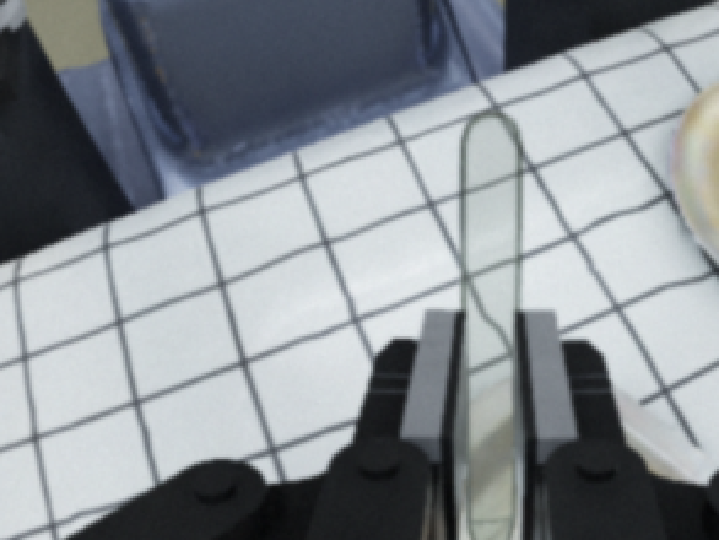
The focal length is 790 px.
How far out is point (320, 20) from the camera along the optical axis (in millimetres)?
479

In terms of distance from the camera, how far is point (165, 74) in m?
0.472

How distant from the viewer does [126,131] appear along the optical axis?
34.17 inches

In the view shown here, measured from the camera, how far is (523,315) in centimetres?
12.3

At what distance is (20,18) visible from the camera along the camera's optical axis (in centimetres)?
42.0

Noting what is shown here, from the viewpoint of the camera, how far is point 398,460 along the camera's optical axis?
0.089 meters

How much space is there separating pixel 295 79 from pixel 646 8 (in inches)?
9.41

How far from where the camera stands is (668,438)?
0.245 metres

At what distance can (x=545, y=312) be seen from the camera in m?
0.123

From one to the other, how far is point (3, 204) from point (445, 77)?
1.050 ft

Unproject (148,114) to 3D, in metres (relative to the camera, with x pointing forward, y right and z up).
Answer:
(0.537, -0.151, 0.105)

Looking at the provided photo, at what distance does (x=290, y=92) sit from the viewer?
52.0cm

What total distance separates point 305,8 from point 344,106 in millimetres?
96

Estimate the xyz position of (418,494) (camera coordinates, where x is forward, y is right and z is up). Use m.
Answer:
(0.085, 0.006, -0.025)

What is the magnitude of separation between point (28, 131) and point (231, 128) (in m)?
0.140

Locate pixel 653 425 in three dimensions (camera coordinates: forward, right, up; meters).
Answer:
(0.248, 0.096, -0.054)
